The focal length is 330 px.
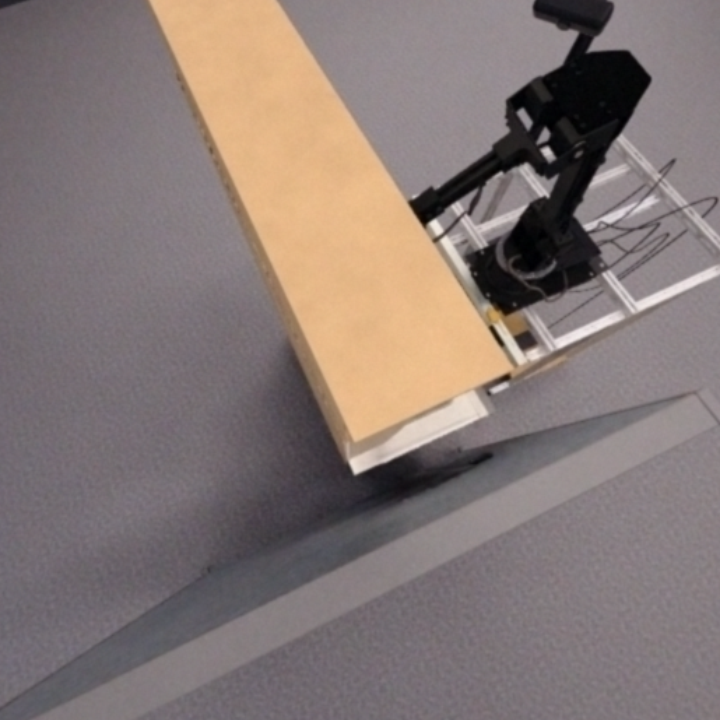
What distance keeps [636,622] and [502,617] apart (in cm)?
42.4

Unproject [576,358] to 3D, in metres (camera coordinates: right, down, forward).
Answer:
(0.848, 0.010, 1.397)

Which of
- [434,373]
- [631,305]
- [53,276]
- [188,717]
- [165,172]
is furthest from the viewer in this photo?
[165,172]

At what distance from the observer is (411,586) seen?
3.536ft

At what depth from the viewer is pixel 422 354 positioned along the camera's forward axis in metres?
0.221

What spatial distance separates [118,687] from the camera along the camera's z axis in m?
0.292

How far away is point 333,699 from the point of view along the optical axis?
0.953 meters

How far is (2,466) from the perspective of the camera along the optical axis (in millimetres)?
1152

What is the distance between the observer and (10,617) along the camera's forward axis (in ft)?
3.210

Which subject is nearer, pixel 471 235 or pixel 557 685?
pixel 471 235

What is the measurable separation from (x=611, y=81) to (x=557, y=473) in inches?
16.22

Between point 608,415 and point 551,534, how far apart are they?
840mm

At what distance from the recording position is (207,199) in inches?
64.16

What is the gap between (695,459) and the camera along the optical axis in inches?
50.09

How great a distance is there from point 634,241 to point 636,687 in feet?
5.467

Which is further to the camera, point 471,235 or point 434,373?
point 471,235

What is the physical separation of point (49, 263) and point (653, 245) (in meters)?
2.722

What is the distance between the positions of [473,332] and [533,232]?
0.518 m

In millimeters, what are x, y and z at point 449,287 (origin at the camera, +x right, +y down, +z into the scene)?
(60, -48, 240)

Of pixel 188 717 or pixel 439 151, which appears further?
pixel 439 151

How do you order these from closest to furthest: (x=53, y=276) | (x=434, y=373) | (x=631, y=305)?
(x=434, y=373) < (x=631, y=305) < (x=53, y=276)

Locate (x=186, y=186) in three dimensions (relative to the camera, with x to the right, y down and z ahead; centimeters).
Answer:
(-87.2, -84.1, 165.4)

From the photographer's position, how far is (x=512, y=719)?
96.3 centimetres
